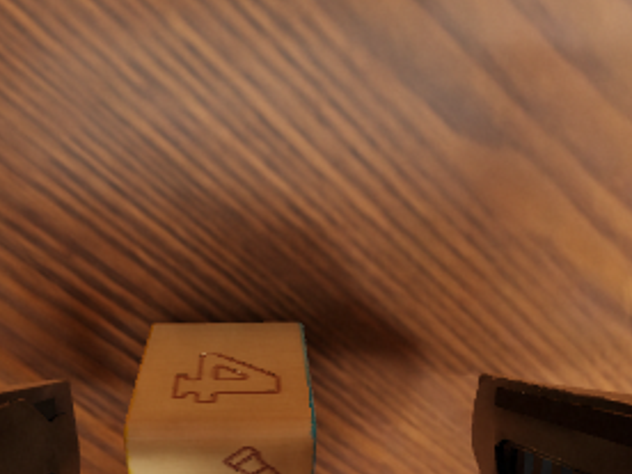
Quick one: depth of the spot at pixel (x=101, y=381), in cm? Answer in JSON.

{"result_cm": 11.8}

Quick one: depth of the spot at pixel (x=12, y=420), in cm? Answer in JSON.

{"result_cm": 7.6}

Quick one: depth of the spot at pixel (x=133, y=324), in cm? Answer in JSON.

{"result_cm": 11.3}

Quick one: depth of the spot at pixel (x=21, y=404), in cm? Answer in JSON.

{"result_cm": 7.9}

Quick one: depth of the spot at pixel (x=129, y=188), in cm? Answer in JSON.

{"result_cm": 10.0}

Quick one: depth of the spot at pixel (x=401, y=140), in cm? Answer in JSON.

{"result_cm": 10.2}

